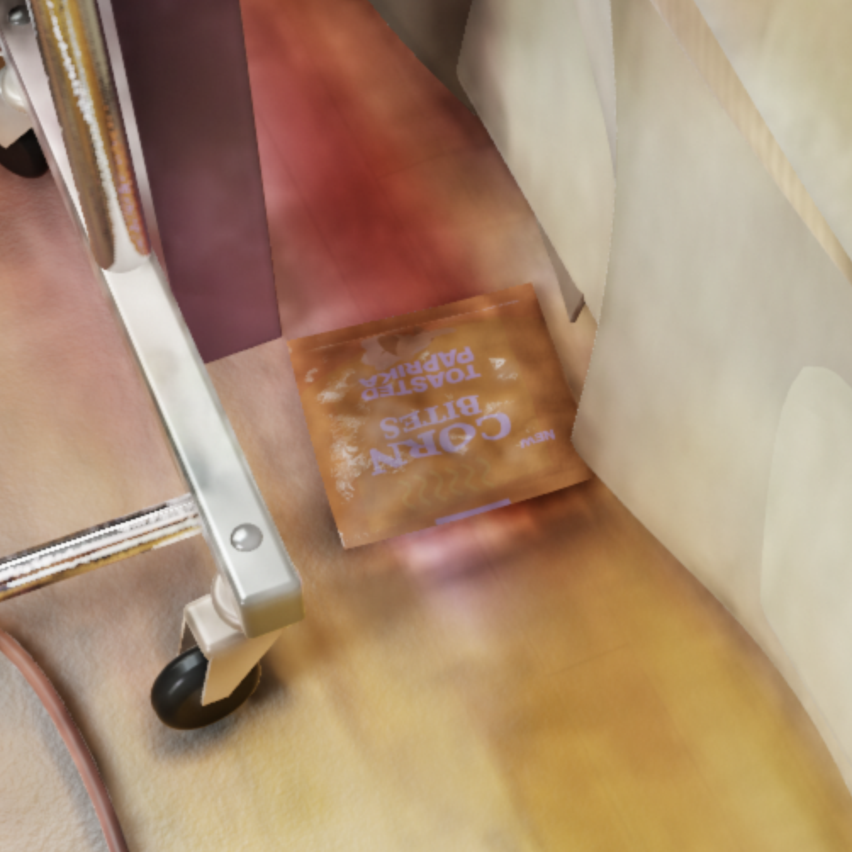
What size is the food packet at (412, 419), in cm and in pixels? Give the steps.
Real span ≈ 12.1 cm
Opposite edges: (314, 446), (566, 378)
Span in the image = sqrt((566 - 314)^2 + (446 - 378)^2) = 261 px
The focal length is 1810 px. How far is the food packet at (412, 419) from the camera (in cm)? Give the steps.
Depth = focal length * real span / span in the image = 1810 * 12.1 / 261 = 83.9 cm
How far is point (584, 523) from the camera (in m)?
0.83
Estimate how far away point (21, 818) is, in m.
0.79
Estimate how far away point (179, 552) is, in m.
0.84
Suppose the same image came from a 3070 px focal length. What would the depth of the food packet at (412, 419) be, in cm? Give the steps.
Depth = focal length * real span / span in the image = 3070 * 12.1 / 261 = 142.3 cm
